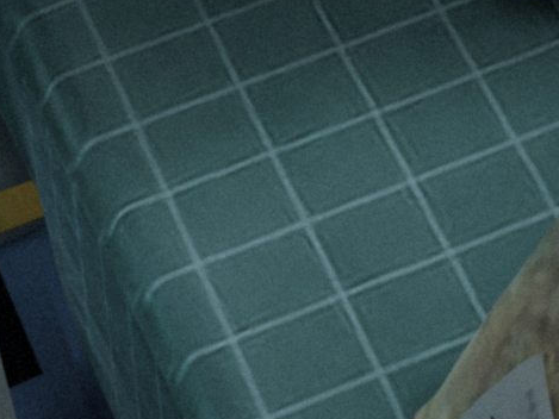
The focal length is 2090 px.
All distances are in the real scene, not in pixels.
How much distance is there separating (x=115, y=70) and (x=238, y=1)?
6.4 centimetres

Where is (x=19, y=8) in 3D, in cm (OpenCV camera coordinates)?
(-11.7, -9.1, 94.5)

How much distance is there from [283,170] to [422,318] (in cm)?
9.4

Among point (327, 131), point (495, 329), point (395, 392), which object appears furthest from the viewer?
point (327, 131)

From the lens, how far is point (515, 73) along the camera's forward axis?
0.895 meters

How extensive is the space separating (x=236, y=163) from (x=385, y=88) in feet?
0.238

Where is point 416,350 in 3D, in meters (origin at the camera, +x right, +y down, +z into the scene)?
(0.054, 0.056, 0.827)

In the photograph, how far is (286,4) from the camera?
3.046ft

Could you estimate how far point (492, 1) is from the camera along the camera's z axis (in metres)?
0.917

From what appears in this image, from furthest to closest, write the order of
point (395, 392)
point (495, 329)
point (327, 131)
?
1. point (327, 131)
2. point (395, 392)
3. point (495, 329)

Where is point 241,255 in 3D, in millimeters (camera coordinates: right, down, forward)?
(-16, 19, 859)

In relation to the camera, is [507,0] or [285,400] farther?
[507,0]

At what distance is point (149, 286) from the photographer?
2.824 ft

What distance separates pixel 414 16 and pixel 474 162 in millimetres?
82

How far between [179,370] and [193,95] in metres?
0.130

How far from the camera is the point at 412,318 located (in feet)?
2.739

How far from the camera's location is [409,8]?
920mm

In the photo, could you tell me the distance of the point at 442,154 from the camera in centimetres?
87.6

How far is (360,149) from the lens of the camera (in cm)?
88.2

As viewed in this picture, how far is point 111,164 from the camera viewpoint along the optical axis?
2.924 feet

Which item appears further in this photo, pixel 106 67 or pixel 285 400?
pixel 106 67

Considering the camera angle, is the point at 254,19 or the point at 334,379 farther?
the point at 254,19

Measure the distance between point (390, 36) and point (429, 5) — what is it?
24 mm
